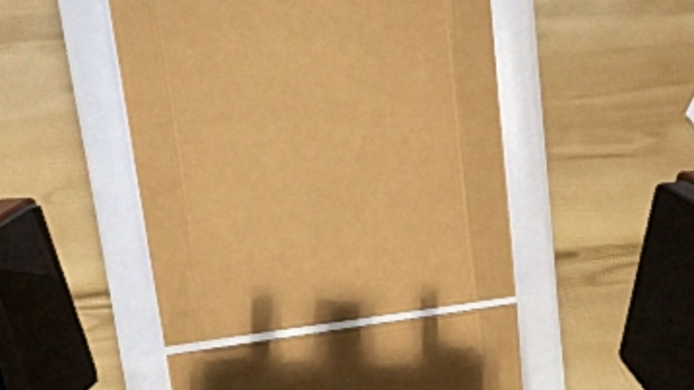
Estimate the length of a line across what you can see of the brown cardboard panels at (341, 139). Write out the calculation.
Physical size ≈ 23.9 cm
Opposite edges: (91, 181), (540, 106)
Size in the image = √((540 − 91)² + (181 − 106)²) = 455 px
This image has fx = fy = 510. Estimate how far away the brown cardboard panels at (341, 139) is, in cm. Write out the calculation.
Distance from the camera = focal length × physical size ÷ size in the image = 510 × 23.9 ÷ 455 = 26.8 cm
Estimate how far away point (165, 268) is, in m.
0.26
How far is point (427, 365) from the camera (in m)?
0.28
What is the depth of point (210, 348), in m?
0.27
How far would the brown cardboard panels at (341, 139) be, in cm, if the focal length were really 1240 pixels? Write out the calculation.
Distance from the camera = focal length × physical size ÷ size in the image = 1240 × 23.9 ÷ 455 = 65.1 cm
